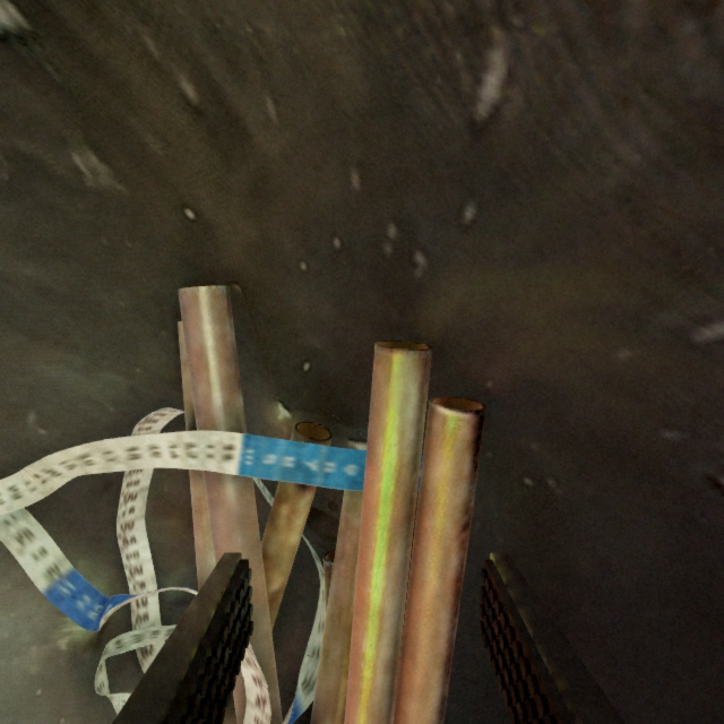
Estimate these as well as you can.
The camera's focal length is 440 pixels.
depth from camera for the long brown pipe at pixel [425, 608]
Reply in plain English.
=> From the look of it, the long brown pipe at pixel [425, 608] is 15.6 centimeters from the camera.
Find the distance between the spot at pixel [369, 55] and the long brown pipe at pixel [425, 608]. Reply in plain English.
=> The distance separating the spot at pixel [369, 55] and the long brown pipe at pixel [425, 608] is roughly 16.2 centimeters.
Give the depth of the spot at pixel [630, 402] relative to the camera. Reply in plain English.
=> The estimated depth of the spot at pixel [630, 402] from the camera is 9.6 centimeters.
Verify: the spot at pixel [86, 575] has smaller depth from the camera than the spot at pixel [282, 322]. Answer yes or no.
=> No.
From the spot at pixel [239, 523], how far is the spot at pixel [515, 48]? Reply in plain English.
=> In the real scene, the spot at pixel [239, 523] and the spot at pixel [515, 48] are separated by 18.3 centimeters, point to point.
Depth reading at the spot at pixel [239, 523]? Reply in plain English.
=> From the viewpoint of this photo, the spot at pixel [239, 523] is 18.5 centimeters away.
